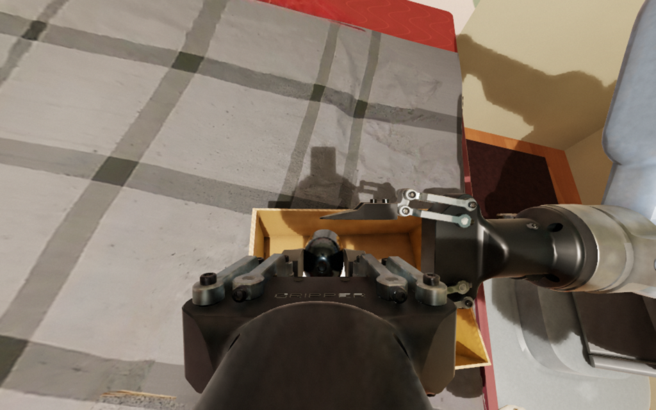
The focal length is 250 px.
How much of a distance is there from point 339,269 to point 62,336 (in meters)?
0.45

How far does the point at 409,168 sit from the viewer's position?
22.70 inches

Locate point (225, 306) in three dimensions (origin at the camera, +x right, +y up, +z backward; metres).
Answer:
(-0.034, -0.034, -0.082)

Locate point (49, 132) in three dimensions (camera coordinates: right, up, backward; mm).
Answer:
(-536, 139, -477)

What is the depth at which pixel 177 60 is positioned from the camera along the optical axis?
574mm

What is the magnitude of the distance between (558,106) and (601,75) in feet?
0.53

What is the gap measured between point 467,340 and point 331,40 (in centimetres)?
74.2

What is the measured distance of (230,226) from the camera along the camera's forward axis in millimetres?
457

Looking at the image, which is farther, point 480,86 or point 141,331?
point 480,86

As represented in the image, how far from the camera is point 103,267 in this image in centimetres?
39.8

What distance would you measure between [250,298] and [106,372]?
436mm

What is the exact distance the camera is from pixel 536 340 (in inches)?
22.93

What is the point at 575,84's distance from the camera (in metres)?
1.03

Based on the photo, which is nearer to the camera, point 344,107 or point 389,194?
point 389,194

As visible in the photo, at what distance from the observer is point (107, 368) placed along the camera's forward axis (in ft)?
1.14

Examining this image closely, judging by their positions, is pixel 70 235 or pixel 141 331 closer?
pixel 141 331

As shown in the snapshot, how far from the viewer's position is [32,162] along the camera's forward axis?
449 mm
